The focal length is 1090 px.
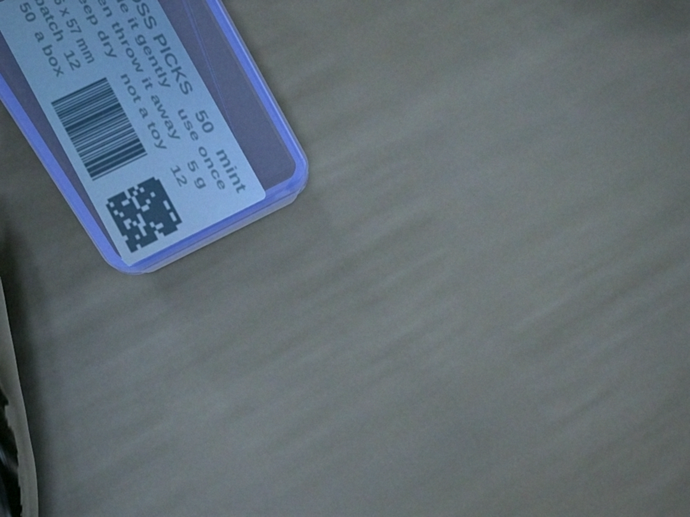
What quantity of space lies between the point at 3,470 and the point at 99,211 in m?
0.057

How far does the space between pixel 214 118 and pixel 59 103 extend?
0.033 m

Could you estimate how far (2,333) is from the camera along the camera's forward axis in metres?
0.233

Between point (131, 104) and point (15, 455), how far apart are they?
0.078 m

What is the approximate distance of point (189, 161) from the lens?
0.235 meters

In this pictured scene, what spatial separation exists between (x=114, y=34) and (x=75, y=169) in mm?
31

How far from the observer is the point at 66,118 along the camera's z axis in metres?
0.233

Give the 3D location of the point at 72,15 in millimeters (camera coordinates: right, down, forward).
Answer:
(-59, -53, 237)

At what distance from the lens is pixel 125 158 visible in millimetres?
233

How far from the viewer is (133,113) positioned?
0.772 ft

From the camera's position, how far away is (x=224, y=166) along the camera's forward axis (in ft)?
0.773

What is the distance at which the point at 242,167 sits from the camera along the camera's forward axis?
236 mm

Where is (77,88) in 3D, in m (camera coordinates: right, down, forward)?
(-0.057, -0.037, 0.235)

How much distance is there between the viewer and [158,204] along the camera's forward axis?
23.3 cm

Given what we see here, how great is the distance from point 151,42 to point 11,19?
1.18 inches

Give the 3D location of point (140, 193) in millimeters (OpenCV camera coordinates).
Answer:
(-44, -14, 233)

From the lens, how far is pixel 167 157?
23.5cm
